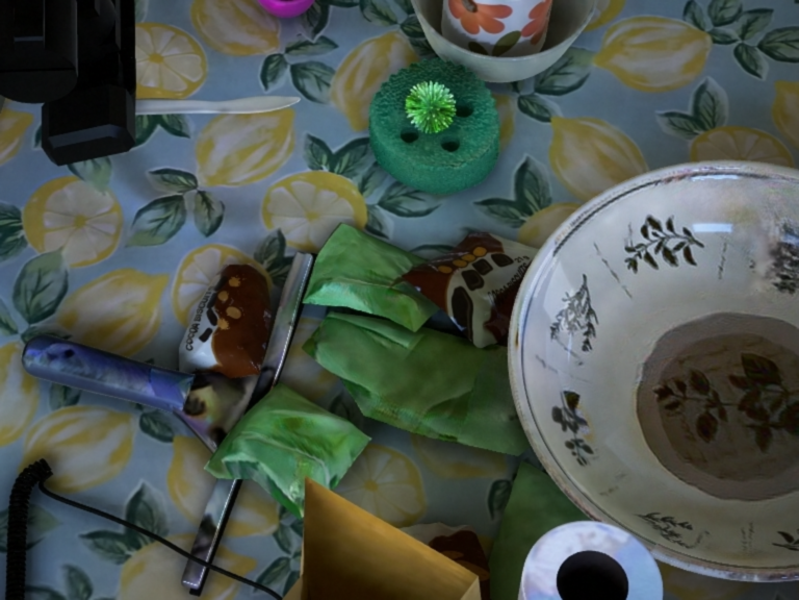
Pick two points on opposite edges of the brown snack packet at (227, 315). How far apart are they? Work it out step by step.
Physical size ≈ 8.3 cm
Endpoints: (218, 371), (237, 263)
Apparent size = √((237 − 218)² + (371 − 263)²) = 110 px
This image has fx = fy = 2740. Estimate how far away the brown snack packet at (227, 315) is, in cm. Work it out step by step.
Depth = focal length × physical size / apparent size = 2740 × 8.3 / 110 = 206.7 cm
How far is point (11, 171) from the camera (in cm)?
203.8
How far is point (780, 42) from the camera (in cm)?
212.2
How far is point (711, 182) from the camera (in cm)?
198.4
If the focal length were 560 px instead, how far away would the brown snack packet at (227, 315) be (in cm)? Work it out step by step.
Depth = focal length × physical size / apparent size = 560 × 8.3 / 110 = 42.3 cm
